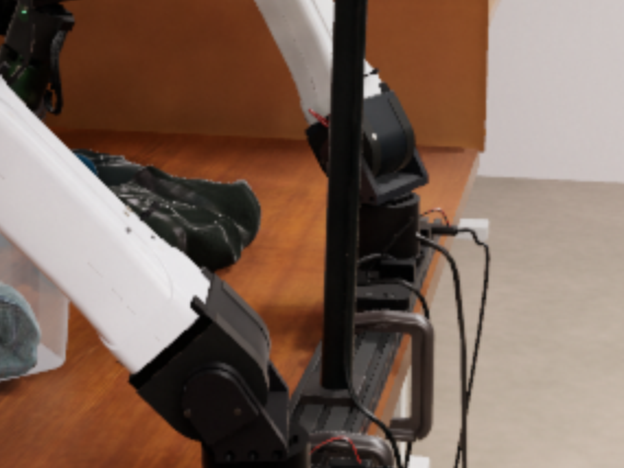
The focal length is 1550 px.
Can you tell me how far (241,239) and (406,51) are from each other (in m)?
0.482

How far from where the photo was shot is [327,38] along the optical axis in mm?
1343

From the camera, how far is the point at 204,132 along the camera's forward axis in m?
1.985

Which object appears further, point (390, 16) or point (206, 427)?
point (390, 16)

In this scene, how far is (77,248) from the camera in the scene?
84.0cm

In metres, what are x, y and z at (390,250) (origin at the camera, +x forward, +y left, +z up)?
(1.348, -0.069, -0.014)

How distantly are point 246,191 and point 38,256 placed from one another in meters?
0.721

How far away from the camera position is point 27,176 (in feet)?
2.719

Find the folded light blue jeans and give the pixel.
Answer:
[5,329]

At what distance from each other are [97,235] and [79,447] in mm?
322

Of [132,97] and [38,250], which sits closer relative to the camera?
[38,250]

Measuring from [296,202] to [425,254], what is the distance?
1.080 feet

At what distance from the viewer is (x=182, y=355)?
0.849 metres

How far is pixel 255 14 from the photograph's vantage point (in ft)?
6.292

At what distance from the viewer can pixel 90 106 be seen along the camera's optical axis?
200.3cm

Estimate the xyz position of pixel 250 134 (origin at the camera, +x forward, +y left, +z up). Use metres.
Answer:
(1.974, 0.078, 0.127)

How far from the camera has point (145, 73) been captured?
1973mm

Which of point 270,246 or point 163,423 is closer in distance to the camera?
point 163,423
